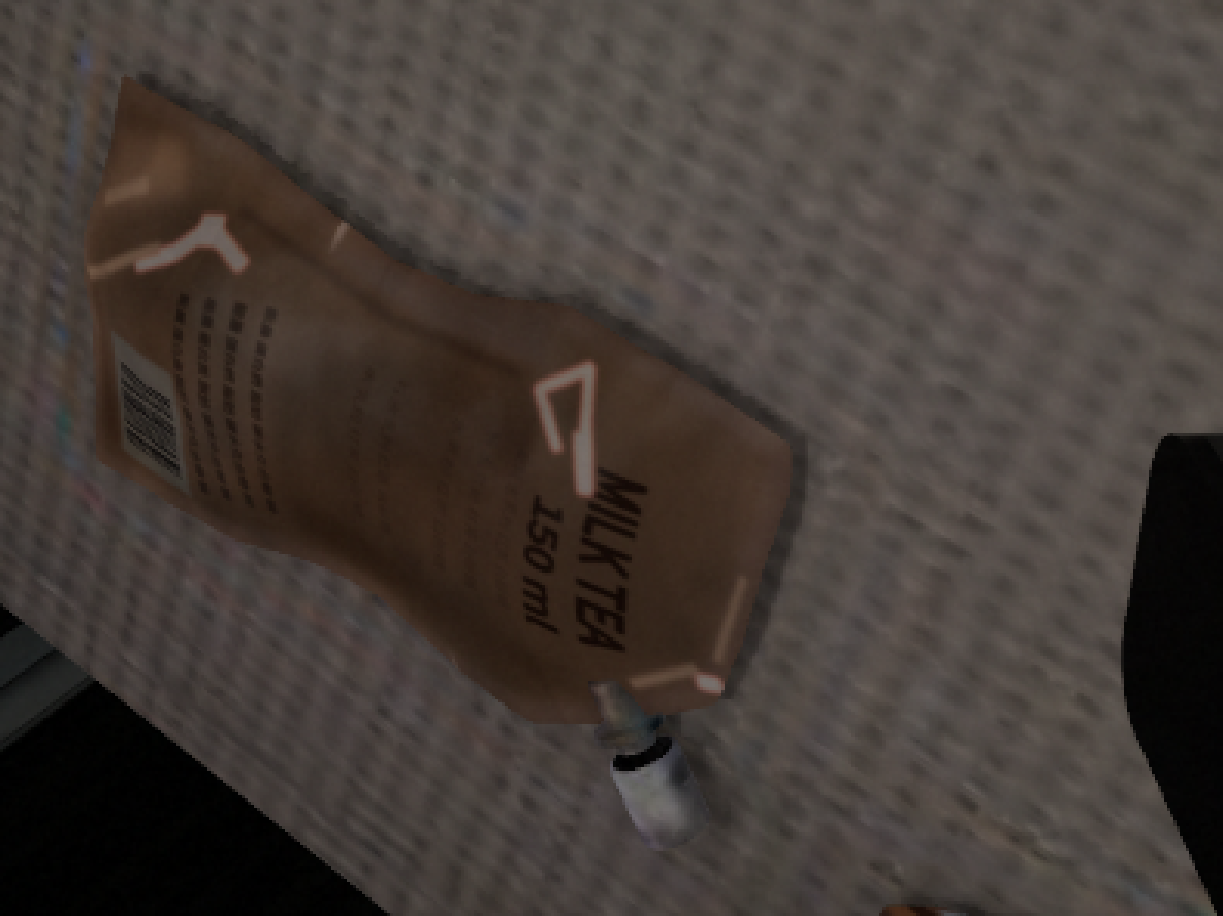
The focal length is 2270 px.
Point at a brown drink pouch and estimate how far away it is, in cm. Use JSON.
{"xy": [441, 493], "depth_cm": 49.6}
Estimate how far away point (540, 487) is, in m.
0.480
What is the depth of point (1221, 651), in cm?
13.2
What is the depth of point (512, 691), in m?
0.526
